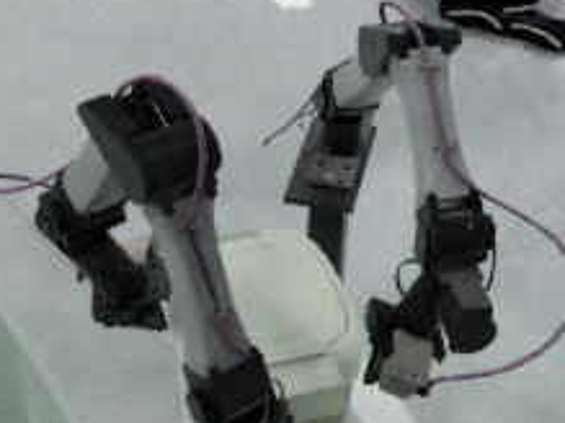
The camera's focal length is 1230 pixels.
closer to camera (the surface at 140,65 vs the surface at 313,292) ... surface at 313,292
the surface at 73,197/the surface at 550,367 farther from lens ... surface at 550,367
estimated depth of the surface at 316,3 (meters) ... 2.99
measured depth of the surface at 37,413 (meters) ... 1.08
